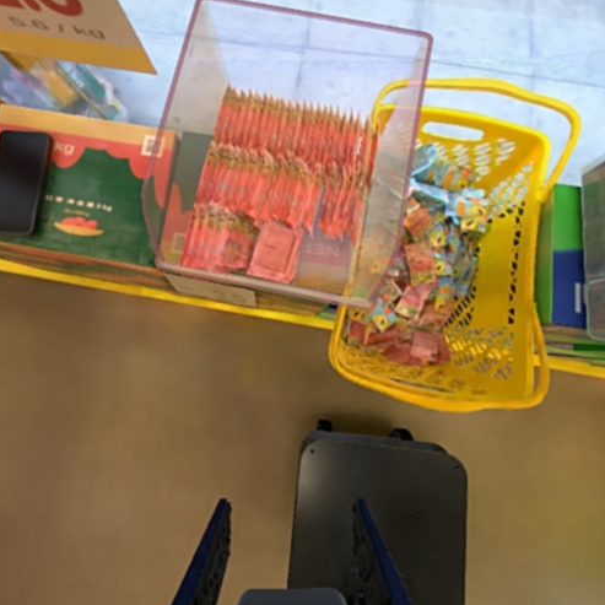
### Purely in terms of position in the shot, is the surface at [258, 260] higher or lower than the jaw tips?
higher

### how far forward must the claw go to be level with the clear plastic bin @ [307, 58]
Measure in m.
0.171 meters

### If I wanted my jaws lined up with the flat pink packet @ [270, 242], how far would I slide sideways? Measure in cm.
left by 2.9 centimeters

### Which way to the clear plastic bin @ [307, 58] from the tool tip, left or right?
right

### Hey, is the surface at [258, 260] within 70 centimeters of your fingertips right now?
yes

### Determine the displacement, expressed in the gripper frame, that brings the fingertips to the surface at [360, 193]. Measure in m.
right by 0.091 meters / up by 0.267 meters / forward by 0.223 meters

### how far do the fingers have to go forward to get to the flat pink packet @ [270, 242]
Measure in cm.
23.5 centimeters

